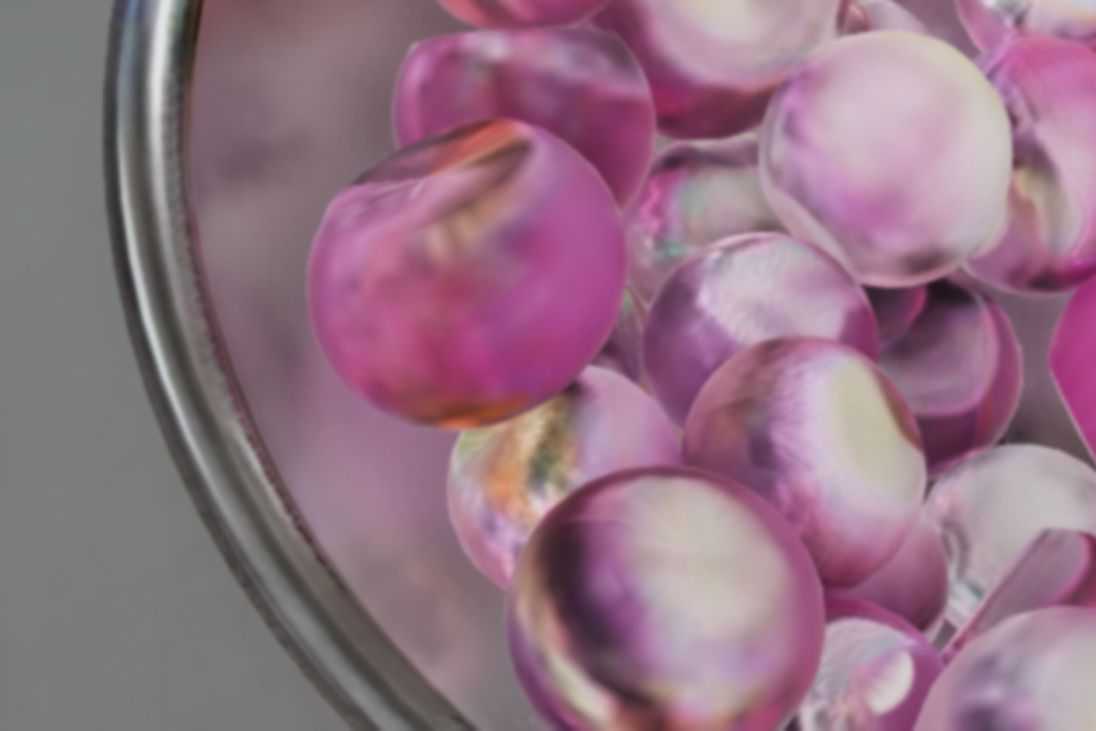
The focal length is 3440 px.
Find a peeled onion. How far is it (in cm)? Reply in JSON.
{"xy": [409, 267], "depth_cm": 57.6}
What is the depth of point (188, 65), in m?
0.593
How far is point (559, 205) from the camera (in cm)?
58.3
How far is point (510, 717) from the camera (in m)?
0.574
